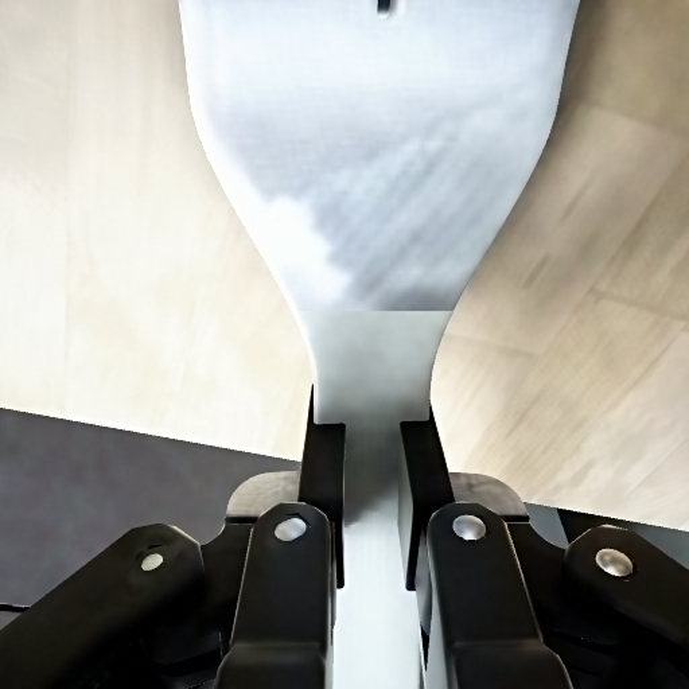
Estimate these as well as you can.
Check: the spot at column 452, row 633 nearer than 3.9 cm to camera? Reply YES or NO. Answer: NO.
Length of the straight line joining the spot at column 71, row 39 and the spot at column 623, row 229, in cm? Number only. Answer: 13.3
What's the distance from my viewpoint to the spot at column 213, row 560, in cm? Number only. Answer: 8.5
